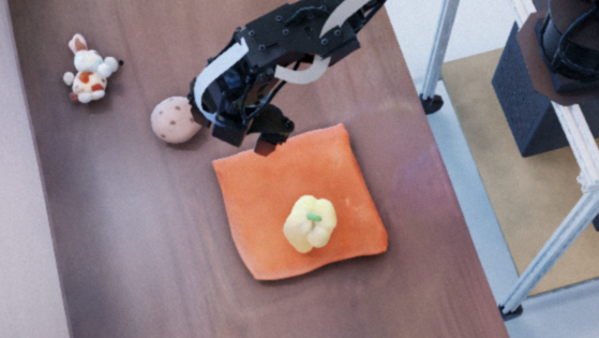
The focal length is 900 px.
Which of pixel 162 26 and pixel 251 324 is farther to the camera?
pixel 162 26

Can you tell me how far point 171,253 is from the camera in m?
0.936

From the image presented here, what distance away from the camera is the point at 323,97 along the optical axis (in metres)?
1.005

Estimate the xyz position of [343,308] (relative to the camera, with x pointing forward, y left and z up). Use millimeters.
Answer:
(912, -44, -141)

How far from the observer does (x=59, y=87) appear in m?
1.013

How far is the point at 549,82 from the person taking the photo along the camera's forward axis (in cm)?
101.8

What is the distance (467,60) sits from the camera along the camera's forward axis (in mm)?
1645

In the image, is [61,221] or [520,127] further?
[520,127]

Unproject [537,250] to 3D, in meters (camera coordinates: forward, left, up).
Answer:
(1.504, -0.396, -0.136)

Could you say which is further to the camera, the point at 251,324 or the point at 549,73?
the point at 549,73

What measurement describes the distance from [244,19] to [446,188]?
0.997 feet

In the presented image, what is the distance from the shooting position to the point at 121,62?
3.284ft

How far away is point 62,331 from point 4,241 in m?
0.100

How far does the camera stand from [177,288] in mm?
922

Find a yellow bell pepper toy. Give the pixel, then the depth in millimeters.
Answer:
[307, 216], 871 millimeters

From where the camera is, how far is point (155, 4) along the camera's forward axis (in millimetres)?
1054

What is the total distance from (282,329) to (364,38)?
1.144ft

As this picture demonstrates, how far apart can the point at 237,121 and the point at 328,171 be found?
211 mm
